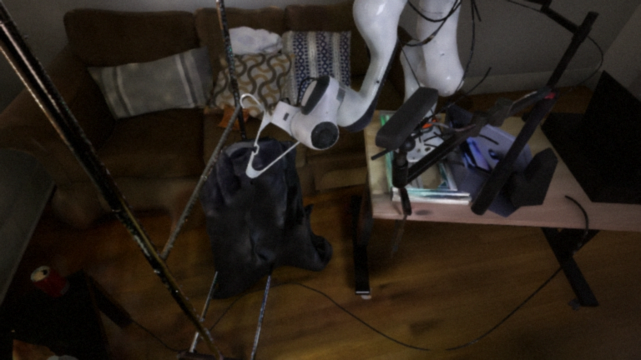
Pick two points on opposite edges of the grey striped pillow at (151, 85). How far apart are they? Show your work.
Real span ≈ 61.0 cm
Edge pixels: (103, 95), (212, 74)
Span in the image = sqrt((212 - 103)^2 + (95 - 74)^2) = 111 px
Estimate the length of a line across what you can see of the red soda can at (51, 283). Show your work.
Real span ≈ 12.7 cm
Edge pixels: (35, 269), (65, 294)
Span in the image = sqrt((65 - 35)^2 + (294 - 269)^2) = 39 px
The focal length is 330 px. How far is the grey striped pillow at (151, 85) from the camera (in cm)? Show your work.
Distance = focal length * real span / span in the image = 330 * 61.0 / 111 = 181.4 cm
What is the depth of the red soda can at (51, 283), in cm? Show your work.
Distance = focal length * real span / span in the image = 330 * 12.7 / 39 = 107.5 cm
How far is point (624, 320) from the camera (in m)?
1.638
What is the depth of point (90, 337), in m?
1.075
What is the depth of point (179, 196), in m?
1.855
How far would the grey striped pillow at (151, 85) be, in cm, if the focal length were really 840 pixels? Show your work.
Distance = focal length * real span / span in the image = 840 * 61.0 / 111 = 461.6 cm
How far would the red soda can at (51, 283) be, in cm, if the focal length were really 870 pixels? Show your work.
Distance = focal length * real span / span in the image = 870 * 12.7 / 39 = 283.3 cm
